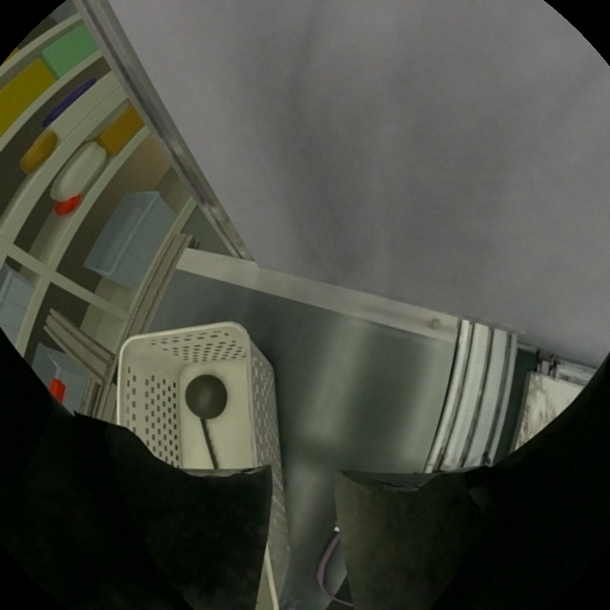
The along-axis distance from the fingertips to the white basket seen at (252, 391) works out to 13 centimeters.
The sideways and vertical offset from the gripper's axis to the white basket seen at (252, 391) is 4 centimeters left and 4 centimeters down.
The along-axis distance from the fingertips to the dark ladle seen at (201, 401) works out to 21 centimeters.
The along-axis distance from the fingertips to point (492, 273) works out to 14 centimeters.
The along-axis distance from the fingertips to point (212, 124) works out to 12 centimeters.
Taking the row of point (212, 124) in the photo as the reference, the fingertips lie below it.
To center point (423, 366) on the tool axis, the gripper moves 14 centimeters right and 6 centimeters down.
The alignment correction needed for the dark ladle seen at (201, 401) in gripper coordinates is 13 centimeters left and 10 centimeters down.
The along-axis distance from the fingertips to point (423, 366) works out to 21 centimeters.
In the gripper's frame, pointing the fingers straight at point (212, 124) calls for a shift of 7 centimeters left and 17 centimeters up.
